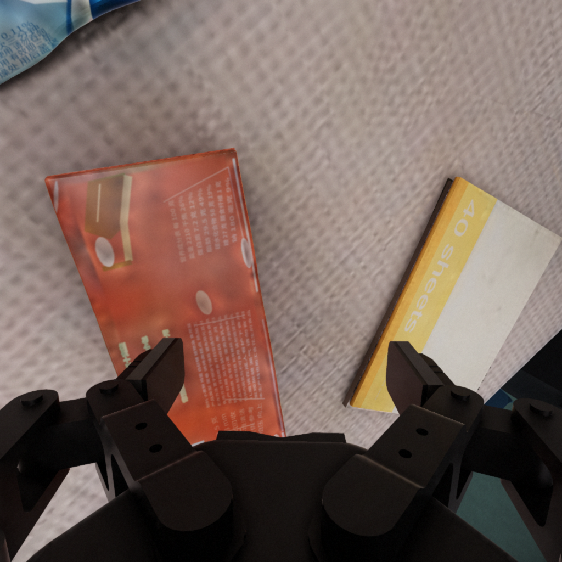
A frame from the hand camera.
Relative to the gripper, how far over to the left or right is the spot at pixel (332, 383) in m?
0.041m to the right
Relative to the gripper, how far over to the left or right is the spot at pixel (392, 4) in m?
0.067m to the right
Relative to the gripper, how far over to the left or right is the spot at pixel (305, 66) in m?
0.011m to the right
how far till the fingertips are even with the spot at pixel (305, 66)
(Unit: m)
0.105m
Distance of the spot at pixel (392, 4) from the lens in m?
0.226m
